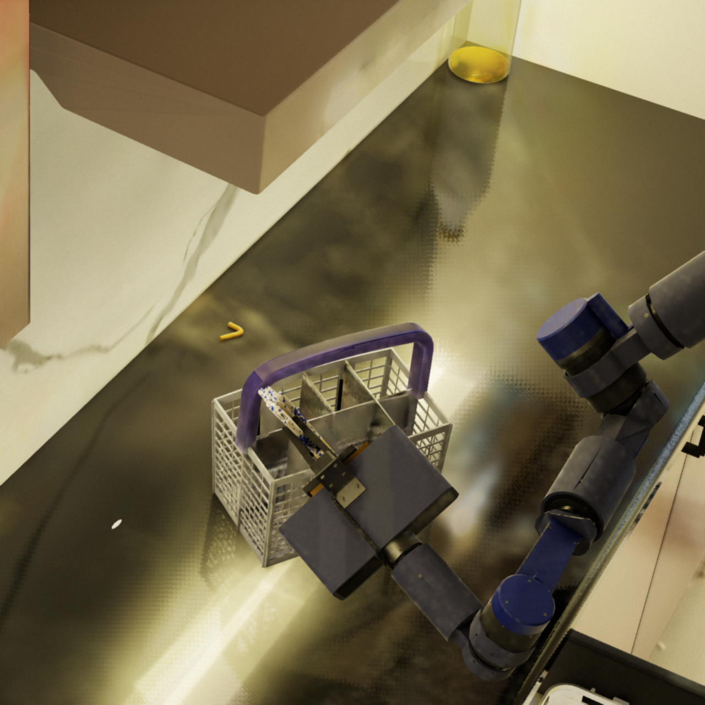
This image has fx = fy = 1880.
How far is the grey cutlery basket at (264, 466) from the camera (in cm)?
195.6
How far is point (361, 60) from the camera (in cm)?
119.0
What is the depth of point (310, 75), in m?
1.128
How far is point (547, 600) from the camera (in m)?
1.650
